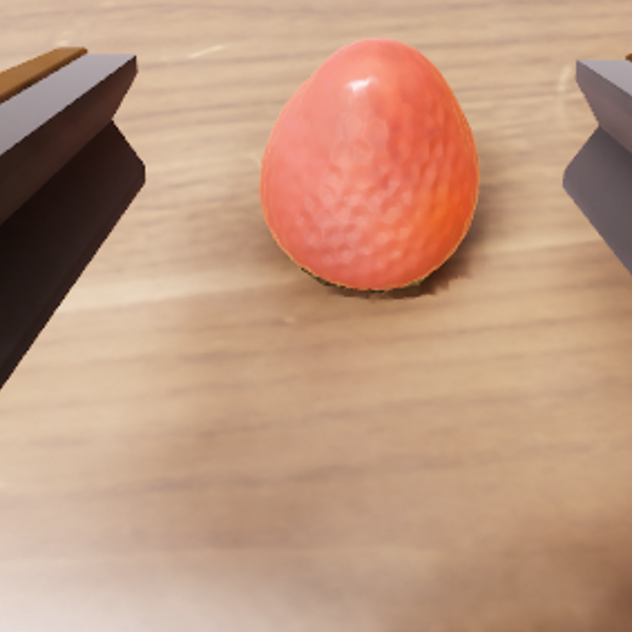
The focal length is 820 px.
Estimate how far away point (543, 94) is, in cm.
18.7
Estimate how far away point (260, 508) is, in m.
0.14
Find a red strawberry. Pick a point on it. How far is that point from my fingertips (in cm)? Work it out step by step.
Where the fingertips would meet: at (354, 111), depth ≈ 13.2 cm
Red strawberry: at (394, 199), depth ≈ 13.7 cm
Forward = object depth - fingertip depth = 13.7 - 13.2 = 0.5 cm
Right of the fingertips ≈ 0.7 cm
Down from the fingertips ≈ 1.4 cm
Distance = √(forward² + right² + down²) = √(0.5² + 0.7² + 1.4²) = 1.6 cm
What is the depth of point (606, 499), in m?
0.14
